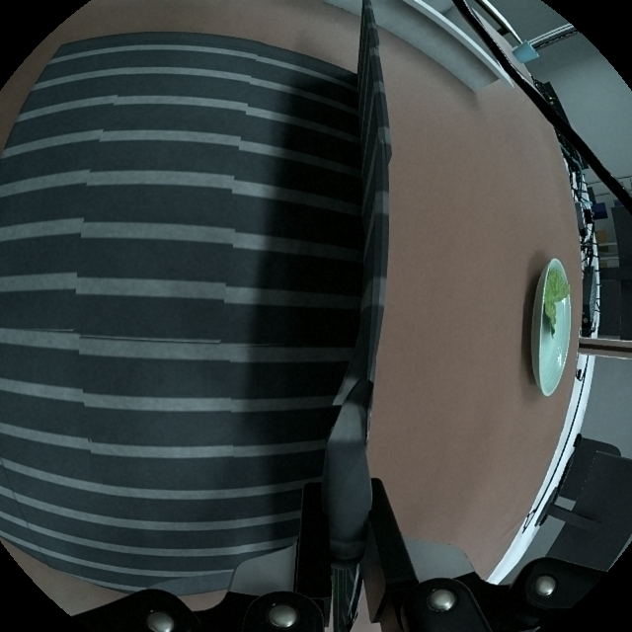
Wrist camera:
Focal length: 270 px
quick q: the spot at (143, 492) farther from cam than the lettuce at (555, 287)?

no

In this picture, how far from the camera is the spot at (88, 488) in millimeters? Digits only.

84

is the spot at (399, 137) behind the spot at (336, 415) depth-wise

yes

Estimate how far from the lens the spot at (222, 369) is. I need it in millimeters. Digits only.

118

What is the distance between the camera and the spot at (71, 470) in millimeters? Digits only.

81

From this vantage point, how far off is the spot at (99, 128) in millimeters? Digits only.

82

